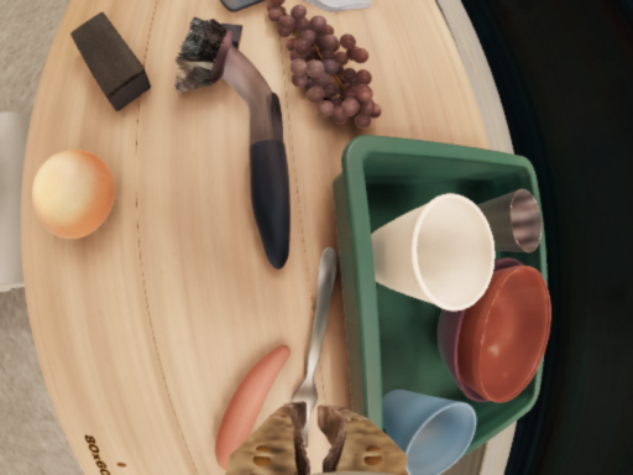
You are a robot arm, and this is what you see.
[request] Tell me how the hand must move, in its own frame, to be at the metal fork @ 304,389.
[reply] 10 millimeters left, then 17 millimeters down, then 86 millimeters forward
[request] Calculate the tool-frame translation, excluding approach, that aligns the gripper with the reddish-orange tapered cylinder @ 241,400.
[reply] 64 millimeters left, then 16 millimeters down
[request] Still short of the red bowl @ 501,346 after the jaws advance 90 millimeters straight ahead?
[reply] yes
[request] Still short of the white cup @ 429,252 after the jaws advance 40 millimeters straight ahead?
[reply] yes
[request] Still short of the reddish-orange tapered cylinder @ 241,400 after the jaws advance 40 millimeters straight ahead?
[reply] yes
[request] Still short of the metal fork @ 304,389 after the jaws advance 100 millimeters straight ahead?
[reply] no
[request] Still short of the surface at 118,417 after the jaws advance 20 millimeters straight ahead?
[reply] yes
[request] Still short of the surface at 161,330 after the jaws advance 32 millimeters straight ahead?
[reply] yes
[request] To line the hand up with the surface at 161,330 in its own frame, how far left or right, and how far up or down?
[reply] 139 millimeters left, then 41 millimeters up
